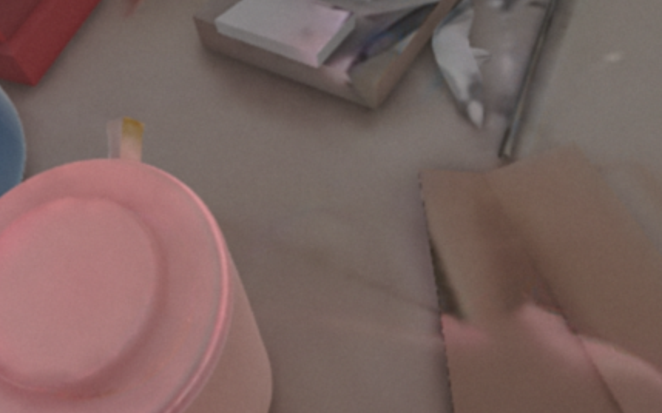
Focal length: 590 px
Operator: does pixel (341,53) sit closer to the lens than the folded cardboard at pixel (577,288) does
[a] Yes
[b] No
Robot: [b]
Operator: Is distance camera to pixel (545,258) smaller than 1000 millimetres?
[a] No
[b] Yes
Robot: [b]
Operator: Would pixel (550,330) be farther from the viewpoint than pixel (124,316)?
[a] No
[b] Yes
Robot: [b]
Operator: Depth comparison between pixel (111,153) and pixel (503,381): which is farther?
[a] pixel (503,381)
[b] pixel (111,153)
Robot: [a]
Operator: How far away from the viewer does pixel (392,67) sit?
[a] 1281 millimetres
[b] 120 millimetres
[c] 265 millimetres
[d] 583 millimetres
Robot: [d]
Operator: From pixel (341,53), how far is the folded cardboard at pixel (577,288)?
[a] 293 millimetres
[b] 413 millimetres
Robot: [a]
